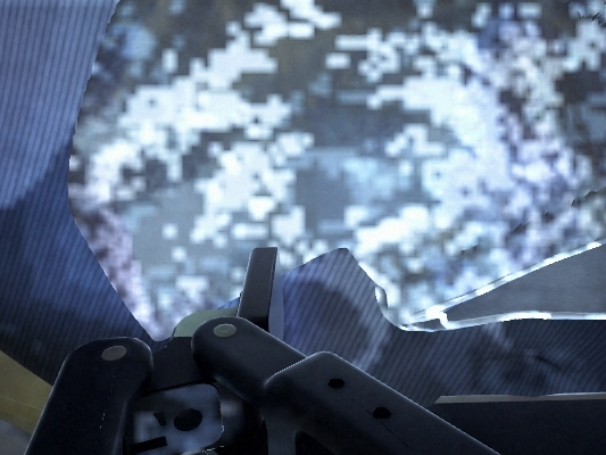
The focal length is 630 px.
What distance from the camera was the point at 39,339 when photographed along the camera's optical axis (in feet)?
0.911

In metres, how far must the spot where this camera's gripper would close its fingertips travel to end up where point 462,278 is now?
0.019

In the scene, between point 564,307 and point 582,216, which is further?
point 564,307

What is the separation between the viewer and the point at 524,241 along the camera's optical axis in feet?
0.500

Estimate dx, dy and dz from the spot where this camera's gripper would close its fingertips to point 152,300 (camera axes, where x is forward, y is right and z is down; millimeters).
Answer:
(5, -78, 12)

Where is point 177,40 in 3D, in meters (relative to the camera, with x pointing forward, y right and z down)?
(0.156, -0.031, -0.046)

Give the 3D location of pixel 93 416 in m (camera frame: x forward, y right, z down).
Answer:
(0.093, -0.030, 0.027)

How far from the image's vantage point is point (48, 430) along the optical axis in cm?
9.1

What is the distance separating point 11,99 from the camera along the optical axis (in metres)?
0.250

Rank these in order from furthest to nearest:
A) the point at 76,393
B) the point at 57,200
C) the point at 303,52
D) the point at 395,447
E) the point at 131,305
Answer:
the point at 57,200 > the point at 131,305 > the point at 303,52 > the point at 76,393 > the point at 395,447

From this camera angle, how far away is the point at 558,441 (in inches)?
3.41

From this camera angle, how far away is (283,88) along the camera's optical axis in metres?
0.151

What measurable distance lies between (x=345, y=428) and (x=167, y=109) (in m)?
0.100

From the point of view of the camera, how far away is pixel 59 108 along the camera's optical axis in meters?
0.252

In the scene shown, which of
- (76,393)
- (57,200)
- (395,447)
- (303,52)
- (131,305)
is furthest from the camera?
(57,200)

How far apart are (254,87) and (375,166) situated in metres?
0.035

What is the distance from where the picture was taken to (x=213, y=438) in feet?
0.374

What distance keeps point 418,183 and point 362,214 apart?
0.017m

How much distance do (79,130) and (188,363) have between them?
0.078m

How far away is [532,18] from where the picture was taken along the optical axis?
0.474 ft

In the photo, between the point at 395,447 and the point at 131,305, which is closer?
the point at 395,447

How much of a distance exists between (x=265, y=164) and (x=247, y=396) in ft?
0.242

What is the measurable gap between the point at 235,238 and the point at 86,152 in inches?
1.70

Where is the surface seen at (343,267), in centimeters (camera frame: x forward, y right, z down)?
(27.0, 1.8, 1.7)

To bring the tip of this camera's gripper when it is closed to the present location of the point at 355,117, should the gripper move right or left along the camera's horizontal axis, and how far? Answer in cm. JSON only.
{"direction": "left", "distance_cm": 2.4}

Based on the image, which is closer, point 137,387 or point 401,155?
point 137,387

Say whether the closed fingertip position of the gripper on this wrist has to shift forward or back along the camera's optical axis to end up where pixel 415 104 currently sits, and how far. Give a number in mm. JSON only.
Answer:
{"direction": "back", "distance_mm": 23}
